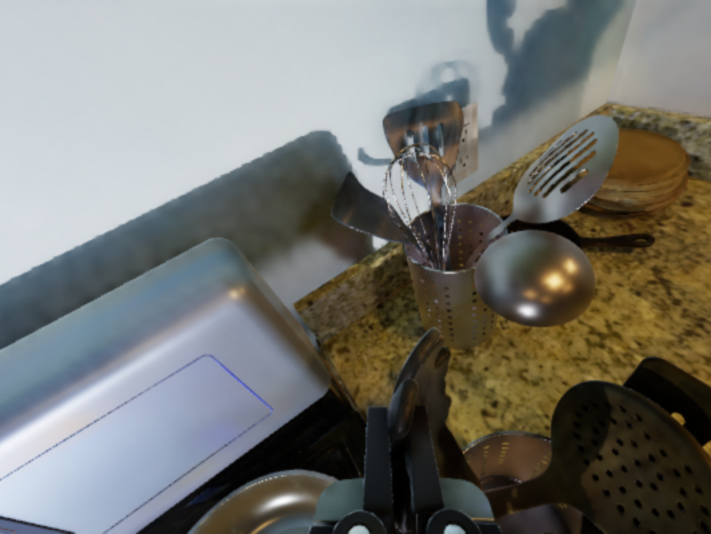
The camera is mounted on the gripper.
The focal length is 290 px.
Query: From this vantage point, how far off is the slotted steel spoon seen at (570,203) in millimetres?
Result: It's roughly 232 mm from the lens.
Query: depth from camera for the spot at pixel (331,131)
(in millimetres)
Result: It's about 346 mm away.
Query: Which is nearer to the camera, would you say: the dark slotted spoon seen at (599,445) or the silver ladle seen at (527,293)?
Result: Should be the dark slotted spoon.
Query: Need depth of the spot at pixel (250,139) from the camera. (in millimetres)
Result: Roughly 313 mm from the viewpoint.
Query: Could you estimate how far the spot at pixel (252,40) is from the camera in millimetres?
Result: 272 mm or so.
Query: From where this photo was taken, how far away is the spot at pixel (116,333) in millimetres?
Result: Estimated at 225 mm.
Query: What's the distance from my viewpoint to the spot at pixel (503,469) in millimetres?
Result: 287 mm.
